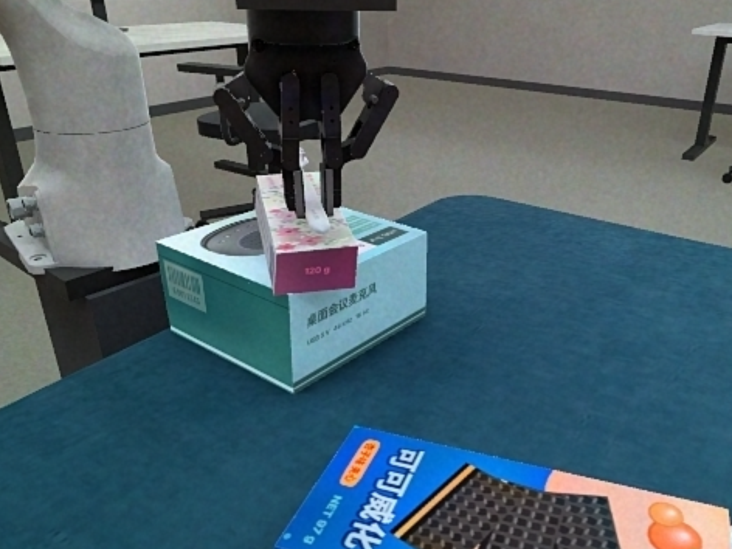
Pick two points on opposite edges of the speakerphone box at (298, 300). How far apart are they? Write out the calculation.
Real span: about 23.4 cm
Edge pixels: (166, 305), (426, 296)
Span in the image = sqrt((426 - 166)^2 + (305 - 296)^2) = 260 px
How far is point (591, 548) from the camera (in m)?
0.324
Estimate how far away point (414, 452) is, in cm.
38.3
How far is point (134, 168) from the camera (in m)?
0.671
